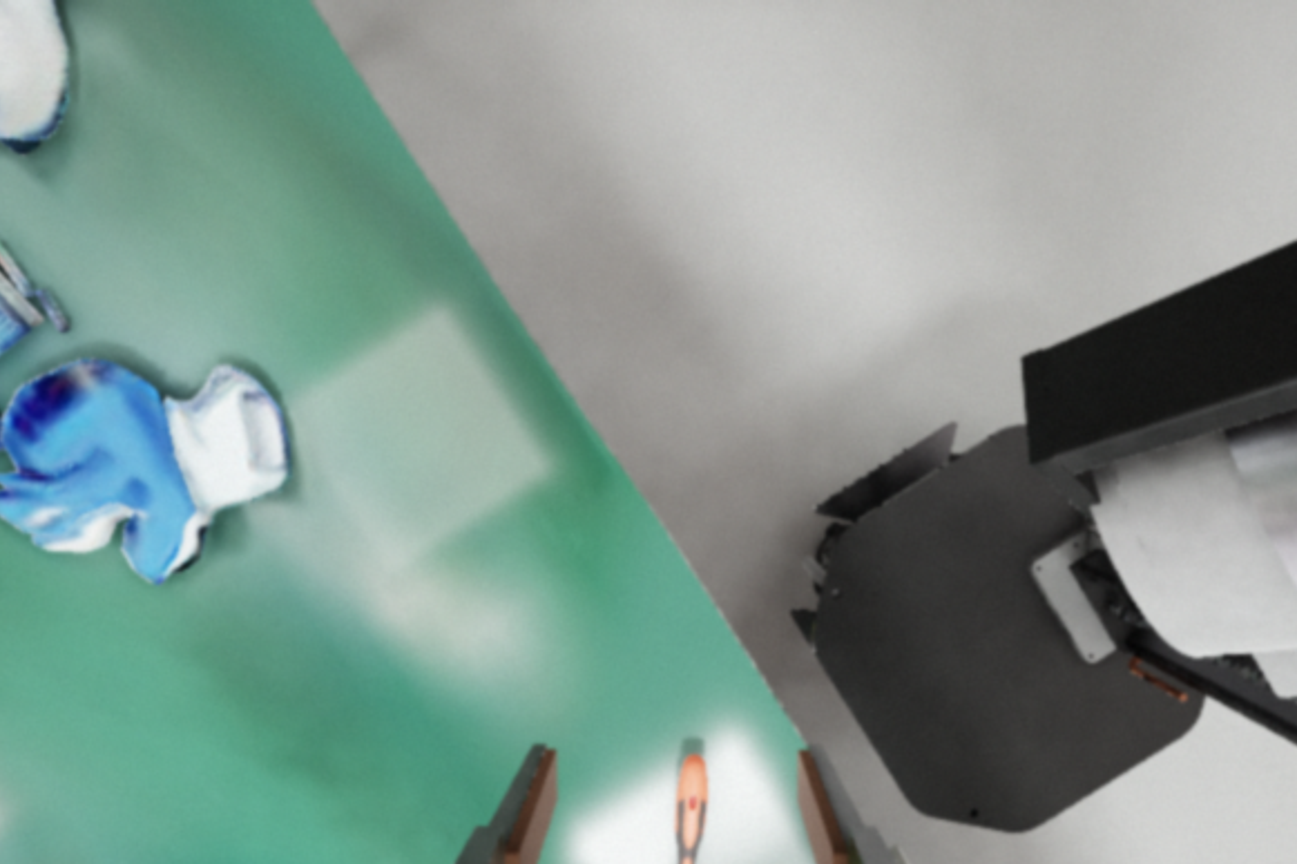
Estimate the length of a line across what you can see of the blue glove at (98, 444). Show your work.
Actual size ≈ 18.3 cm
Endpoints: (4, 414), (263, 497)
Apparent size = √((263 − 4)² + (497 − 414)²) = 272 px
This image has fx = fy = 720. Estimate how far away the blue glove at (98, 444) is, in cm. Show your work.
Distance = focal length × actual size ÷ apparent size = 720 × 18.3 ÷ 272 = 48.4 cm
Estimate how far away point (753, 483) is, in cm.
130.9
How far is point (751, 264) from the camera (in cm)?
127.9
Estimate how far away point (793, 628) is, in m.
1.331
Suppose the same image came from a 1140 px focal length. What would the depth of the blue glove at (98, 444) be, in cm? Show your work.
Distance = focal length × actual size ÷ apparent size = 1140 × 18.3 ÷ 272 = 76.7 cm
